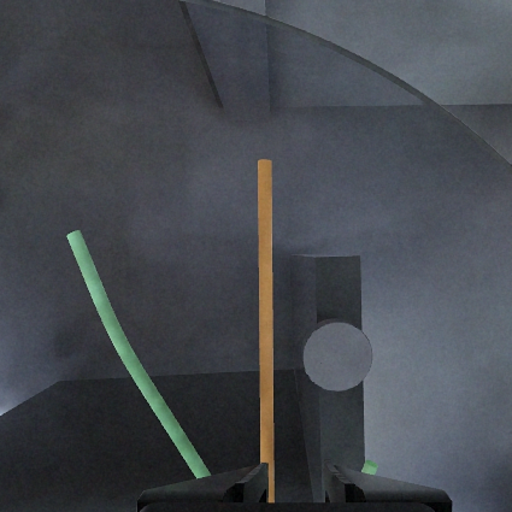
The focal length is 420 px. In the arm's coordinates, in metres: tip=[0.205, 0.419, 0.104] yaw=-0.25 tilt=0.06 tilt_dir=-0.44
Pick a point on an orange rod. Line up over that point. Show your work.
Orange rod: at (264, 253)
Spot straight below the gripper: (293, 449)
Error right in the image ≈ -0.013 m
Error up in the image ≈ 0.092 m
Image right, in the arm's axes = (cos(yaw), sin(yaw)) = (cos(-0.25), sin(-0.25)) = (0.969, -0.247)
Image up, in the arm's axes = (-sin(yaw), cos(yaw)) = (0.247, 0.969)
Move = error right · image right + error up · image up = -0.013 · (0.969, -0.247) + 0.092 · (0.247, 0.969) = (0.010, 0.092) m
Goal = tip + move = (0.205, 0.419) + (0.010, 0.092) = (0.215, 0.511) m
Length of the move = √(0.010² + 0.092²) = 0.093 m
Lined up before the move (within 0.02 m)? 0.093 ≥ 0.02, so no
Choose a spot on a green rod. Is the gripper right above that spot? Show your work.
Green rod: at (104, 306)
Spot straight below the gripper: (293, 449)
Error right in the image ≈ -0.084 m
Error up in the image ≈ 0.068 m
Image right, in the arm's axes = (cos(yaw), sin(yaw)) = (cos(-0.25), sin(-0.25)) = (0.969, -0.247)
Image up, in the arm's axes = (-sin(yaw), cos(yaw)) = (0.247, 0.969)
Move = error right · image right + error up · image up = -0.084 · (0.969, -0.247) + 0.068 · (0.247, 0.969) = (-0.065, 0.087) m
Goal = tip + move = (0.205, 0.419) + (-0.065, 0.087) = (0.140, 0.506) m
Length of the move = √((-0.065)² + 0.087²) = 0.109 m
Lined up (within 0.02 m)? 0.109 ≥ 0.02, so no
